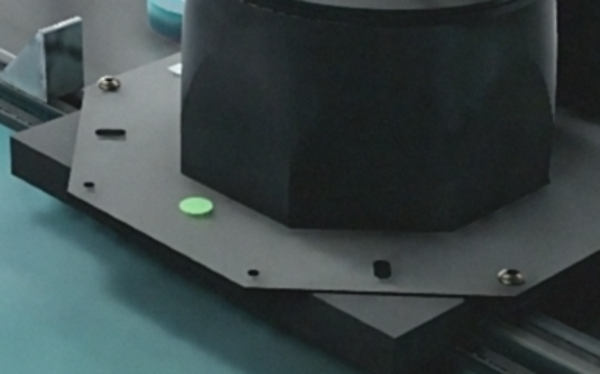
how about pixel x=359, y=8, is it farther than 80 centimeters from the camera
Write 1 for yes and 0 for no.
0
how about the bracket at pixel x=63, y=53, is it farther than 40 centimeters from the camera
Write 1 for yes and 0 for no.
1
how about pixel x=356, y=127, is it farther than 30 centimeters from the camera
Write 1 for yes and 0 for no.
1
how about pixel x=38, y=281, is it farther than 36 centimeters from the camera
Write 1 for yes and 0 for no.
1
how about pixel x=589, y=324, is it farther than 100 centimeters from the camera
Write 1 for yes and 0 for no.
0
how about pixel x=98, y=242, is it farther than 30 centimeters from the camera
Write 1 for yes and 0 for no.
1
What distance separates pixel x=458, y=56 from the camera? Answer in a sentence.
I'd estimate 59.9 centimeters.
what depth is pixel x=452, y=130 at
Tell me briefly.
Depth: 60.6 centimeters.
